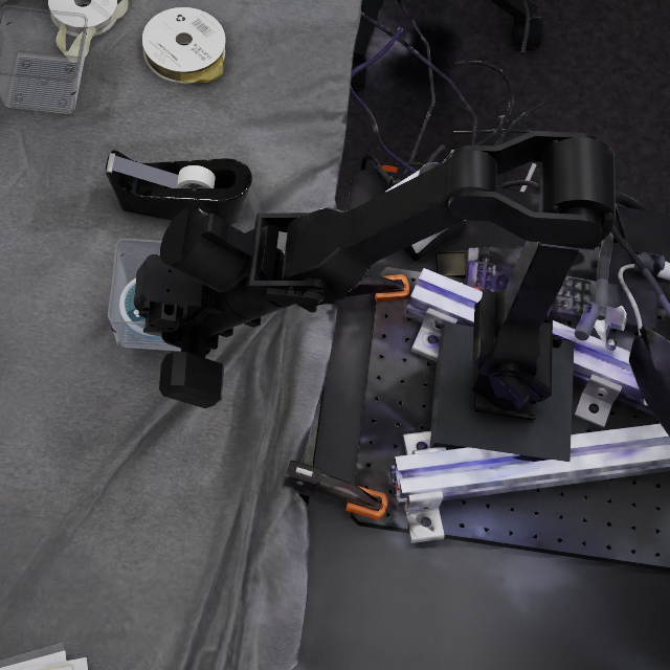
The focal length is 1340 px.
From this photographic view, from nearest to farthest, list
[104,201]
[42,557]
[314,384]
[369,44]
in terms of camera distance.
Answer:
1. [42,557]
2. [314,384]
3. [104,201]
4. [369,44]

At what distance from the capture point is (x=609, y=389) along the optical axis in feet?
4.670

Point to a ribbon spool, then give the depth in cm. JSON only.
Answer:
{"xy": [202, 64], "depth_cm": 160.2}

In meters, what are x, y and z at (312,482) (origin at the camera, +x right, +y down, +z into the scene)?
(-0.023, 0.148, 1.347)

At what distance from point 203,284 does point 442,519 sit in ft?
1.208

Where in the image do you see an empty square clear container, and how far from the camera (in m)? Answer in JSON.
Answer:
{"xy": [56, 49], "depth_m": 1.597}

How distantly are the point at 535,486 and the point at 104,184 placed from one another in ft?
1.949

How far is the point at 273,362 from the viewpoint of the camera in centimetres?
144.2

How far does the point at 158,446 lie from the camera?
1.388 meters

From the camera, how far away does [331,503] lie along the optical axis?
1384 millimetres

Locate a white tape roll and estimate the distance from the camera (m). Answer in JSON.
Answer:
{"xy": [201, 178], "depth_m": 1.476}

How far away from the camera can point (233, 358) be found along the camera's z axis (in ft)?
4.722

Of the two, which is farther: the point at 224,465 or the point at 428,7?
the point at 428,7

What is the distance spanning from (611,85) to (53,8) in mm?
1319

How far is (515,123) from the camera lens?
2.334 meters

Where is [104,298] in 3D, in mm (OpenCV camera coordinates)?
(-253, -40, 1471)

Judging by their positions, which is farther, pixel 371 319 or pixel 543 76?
pixel 543 76

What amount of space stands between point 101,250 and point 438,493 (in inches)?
18.45

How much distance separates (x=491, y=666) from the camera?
1321 mm

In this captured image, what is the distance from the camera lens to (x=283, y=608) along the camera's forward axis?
1.321 metres
